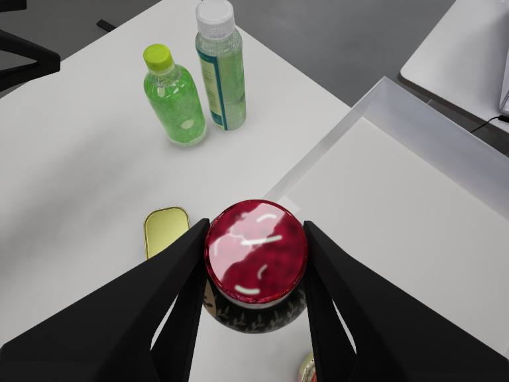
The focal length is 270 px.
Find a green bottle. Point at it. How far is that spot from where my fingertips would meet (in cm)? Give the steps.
Where the fingertips would meet: at (256, 230), depth ≈ 11.8 cm
Green bottle: at (222, 88), depth ≈ 34.7 cm
Ahead = object depth − fingertip depth = 34.7 − 11.8 = 22.9 cm
Right of the fingertips ≈ -4.2 cm
Down from the fingertips ≈ -14.8 cm
Distance = √(ahead² + right² + down²) = √(22.9² + (-4.2)² + (-14.8)²) = 27.6 cm
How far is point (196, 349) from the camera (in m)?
0.326
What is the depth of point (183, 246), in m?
0.085
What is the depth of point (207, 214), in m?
0.388
